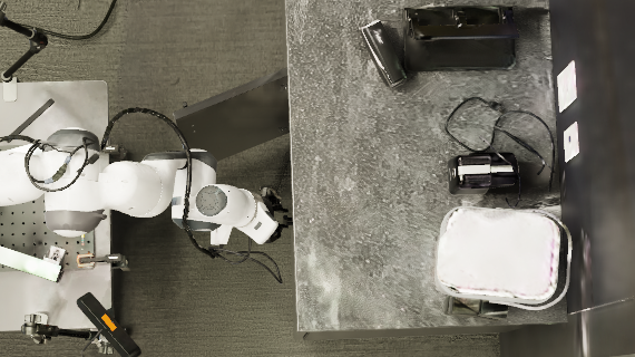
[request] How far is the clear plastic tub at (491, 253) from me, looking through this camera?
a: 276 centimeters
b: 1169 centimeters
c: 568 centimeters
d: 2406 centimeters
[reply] a: 276 centimeters
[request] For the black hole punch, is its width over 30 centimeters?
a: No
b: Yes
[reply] a: No
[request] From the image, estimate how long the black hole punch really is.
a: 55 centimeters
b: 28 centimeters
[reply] b: 28 centimeters
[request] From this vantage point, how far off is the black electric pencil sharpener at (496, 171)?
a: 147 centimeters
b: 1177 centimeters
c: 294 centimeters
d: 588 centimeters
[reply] c: 294 centimeters
